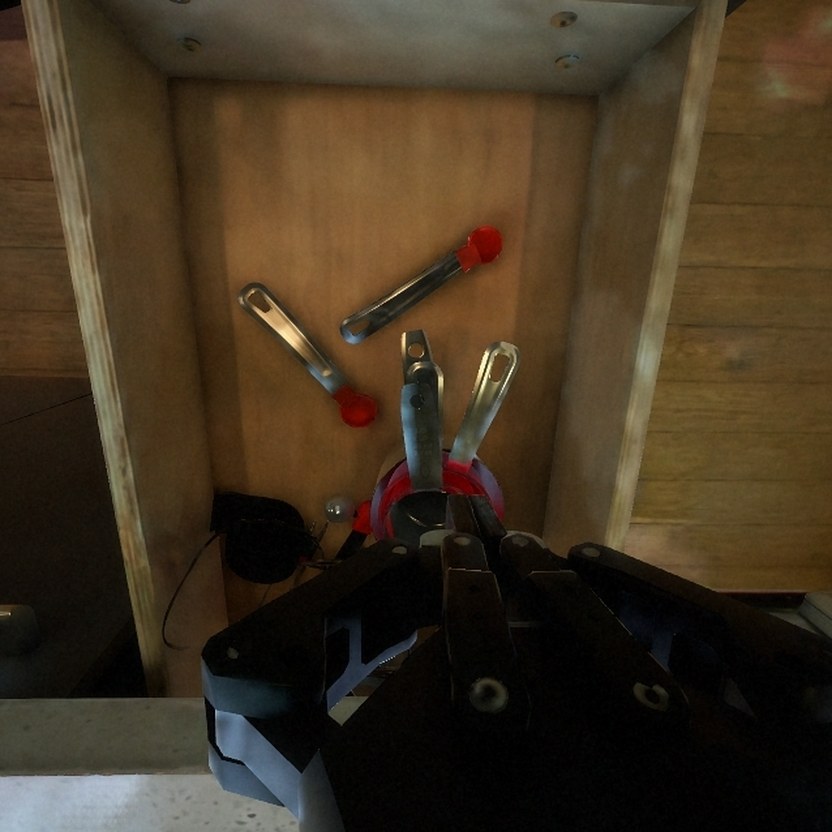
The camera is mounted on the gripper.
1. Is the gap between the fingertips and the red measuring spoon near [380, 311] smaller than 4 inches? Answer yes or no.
no
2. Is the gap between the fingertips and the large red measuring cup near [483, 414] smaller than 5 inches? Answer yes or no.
yes
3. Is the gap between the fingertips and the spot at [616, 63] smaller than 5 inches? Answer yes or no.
no
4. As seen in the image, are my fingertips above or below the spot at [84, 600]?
above
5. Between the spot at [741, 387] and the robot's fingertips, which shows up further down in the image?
the robot's fingertips
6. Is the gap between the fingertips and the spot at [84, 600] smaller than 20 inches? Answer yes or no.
yes
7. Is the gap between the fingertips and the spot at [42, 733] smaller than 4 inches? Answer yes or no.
no
